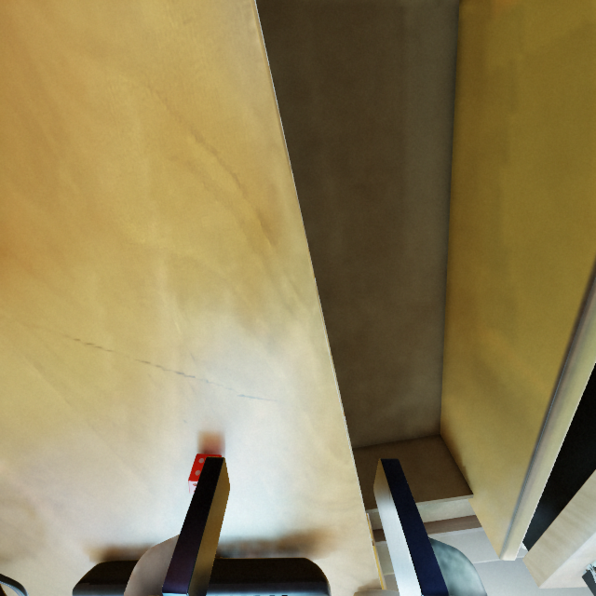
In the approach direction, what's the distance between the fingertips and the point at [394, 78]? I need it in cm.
24.3 cm.
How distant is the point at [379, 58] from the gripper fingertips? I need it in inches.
13.1 in.
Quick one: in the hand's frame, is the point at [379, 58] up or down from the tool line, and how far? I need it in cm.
Up by 21.8 cm.
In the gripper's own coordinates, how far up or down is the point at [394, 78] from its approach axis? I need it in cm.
Up by 20.3 cm.
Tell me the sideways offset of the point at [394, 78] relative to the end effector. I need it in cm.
Right by 9.3 cm.
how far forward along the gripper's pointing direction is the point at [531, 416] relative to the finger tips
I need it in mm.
106 mm.
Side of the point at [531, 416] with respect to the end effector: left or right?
Right.
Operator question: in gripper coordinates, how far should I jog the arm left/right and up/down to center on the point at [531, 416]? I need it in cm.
Right by 22.4 cm, down by 9.7 cm.
